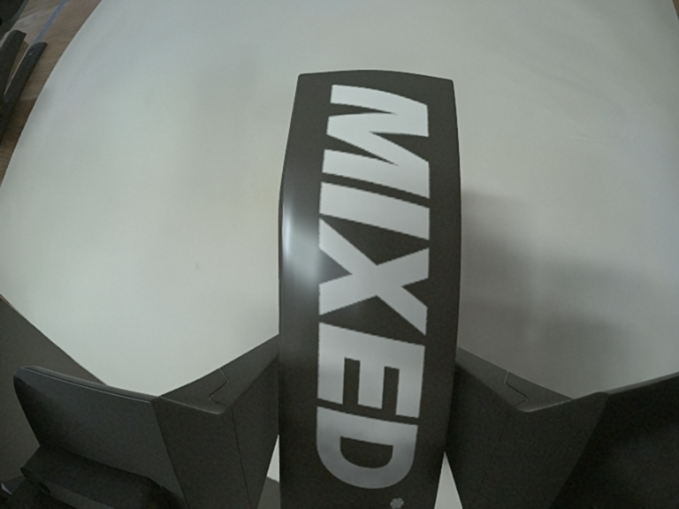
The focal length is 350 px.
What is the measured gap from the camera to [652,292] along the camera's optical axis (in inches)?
5.91

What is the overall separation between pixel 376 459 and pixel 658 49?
36.2cm

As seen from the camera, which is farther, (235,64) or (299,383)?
(235,64)

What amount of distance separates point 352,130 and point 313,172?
13 mm

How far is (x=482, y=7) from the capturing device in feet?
0.64

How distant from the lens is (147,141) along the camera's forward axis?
0.21m

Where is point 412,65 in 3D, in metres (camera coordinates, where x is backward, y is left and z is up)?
(-0.190, -0.045, 0.116)

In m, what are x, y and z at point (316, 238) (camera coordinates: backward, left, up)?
(-0.075, 0.005, 0.004)

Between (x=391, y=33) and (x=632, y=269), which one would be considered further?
(x=391, y=33)

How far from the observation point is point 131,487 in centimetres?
3.4

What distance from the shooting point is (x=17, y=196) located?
0.23 metres

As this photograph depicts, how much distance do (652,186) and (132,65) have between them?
1.309ft

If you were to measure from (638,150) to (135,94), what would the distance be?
364 millimetres

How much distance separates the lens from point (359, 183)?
75 millimetres

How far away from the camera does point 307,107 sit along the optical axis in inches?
3.00

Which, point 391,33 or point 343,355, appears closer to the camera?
point 343,355

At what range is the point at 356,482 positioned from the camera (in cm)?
7.2

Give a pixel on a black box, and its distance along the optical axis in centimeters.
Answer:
[393, 286], 7.4 centimeters
